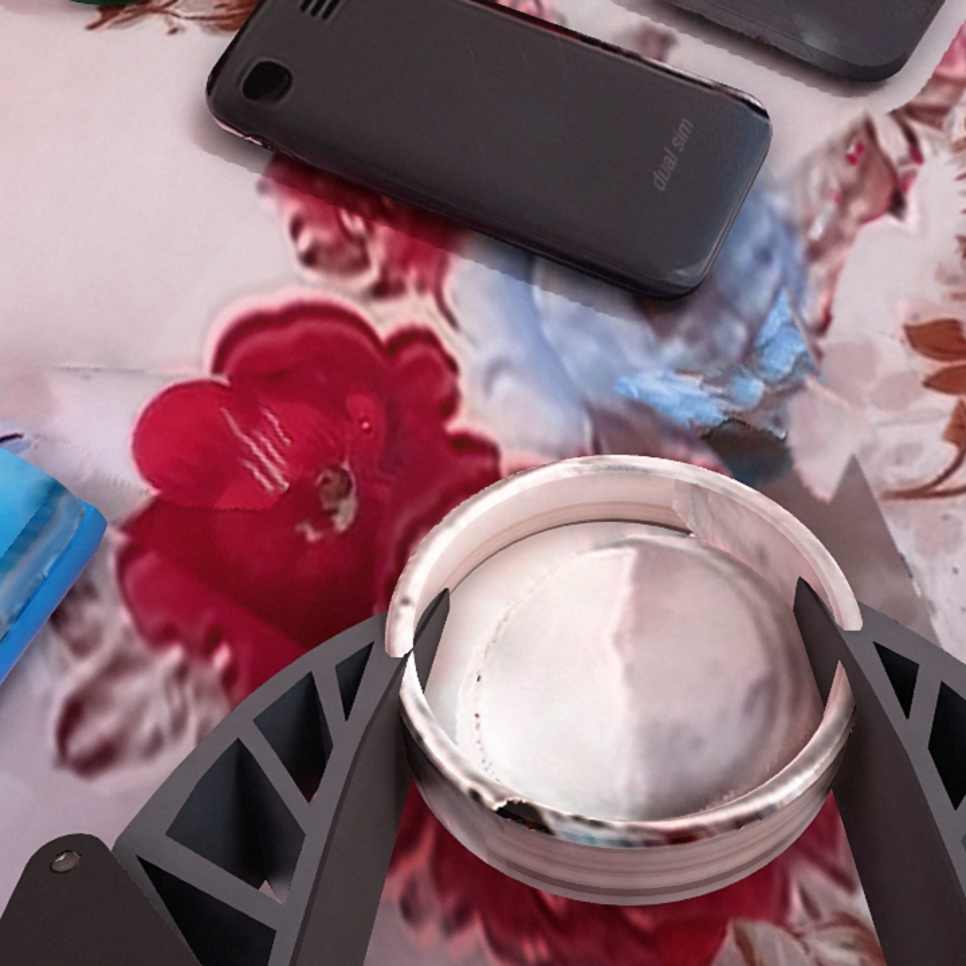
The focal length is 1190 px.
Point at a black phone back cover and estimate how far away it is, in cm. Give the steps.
Location: (324, 81)
Edge pixels: (247, 18), (739, 212)
Apparent size = sqrt((739 - 247)^2 + (212 - 18)^2) = 529 px
Physical size: about 10.7 cm
Distance = focal length * physical size / apparent size = 1190 * 10.7 / 529 = 24.1 cm
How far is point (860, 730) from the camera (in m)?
0.14
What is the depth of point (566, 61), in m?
0.24
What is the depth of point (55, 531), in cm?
19.6
